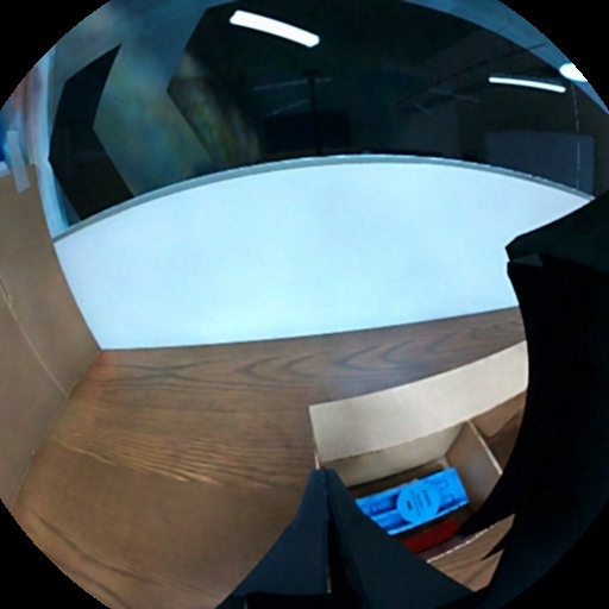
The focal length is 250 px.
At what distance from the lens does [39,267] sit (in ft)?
1.213

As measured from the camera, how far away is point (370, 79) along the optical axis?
0.333m

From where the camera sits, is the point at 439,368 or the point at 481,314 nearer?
the point at 439,368

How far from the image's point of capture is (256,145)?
1.322 ft

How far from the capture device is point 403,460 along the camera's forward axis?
257mm

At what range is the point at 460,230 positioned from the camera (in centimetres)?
46.1

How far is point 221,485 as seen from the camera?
0.932 feet

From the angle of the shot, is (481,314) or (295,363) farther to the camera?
(481,314)

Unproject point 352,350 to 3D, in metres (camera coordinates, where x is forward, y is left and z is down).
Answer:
(0.523, -0.104, 0.099)

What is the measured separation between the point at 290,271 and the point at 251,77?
41.2 cm

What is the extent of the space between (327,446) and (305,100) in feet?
1.708

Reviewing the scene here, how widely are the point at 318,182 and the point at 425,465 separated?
49.7cm

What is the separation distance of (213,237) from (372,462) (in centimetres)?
46.1

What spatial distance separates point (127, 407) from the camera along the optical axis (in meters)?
0.411

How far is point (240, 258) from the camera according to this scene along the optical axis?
483 mm

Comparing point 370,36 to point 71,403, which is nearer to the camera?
point 370,36

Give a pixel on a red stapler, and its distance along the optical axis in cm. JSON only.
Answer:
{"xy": [413, 542], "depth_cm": 16.4}

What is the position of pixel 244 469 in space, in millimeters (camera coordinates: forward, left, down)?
(310, 90, 248)
